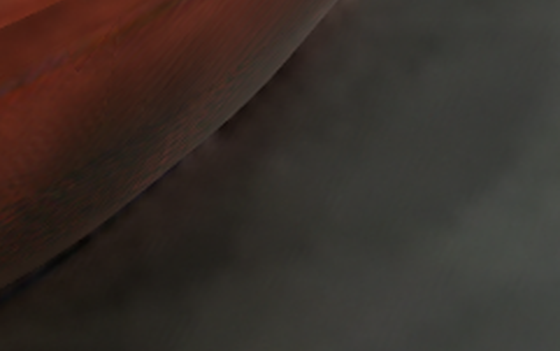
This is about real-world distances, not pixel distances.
<question>How far is it from the spot at (238, 259) over to the spot at (328, 326)?</question>
<answer>0.034 m</answer>
<question>Need depth of the spot at (238, 259) from the camera.</question>
<answer>0.679 m</answer>
<question>Depth to the spot at (145, 175), please.</question>
<answer>0.638 m</answer>
<question>Is it more than 0.45 m from the camera to the spot at (214, 263)? Write 1 for yes and 0 for no.</question>
<answer>1</answer>
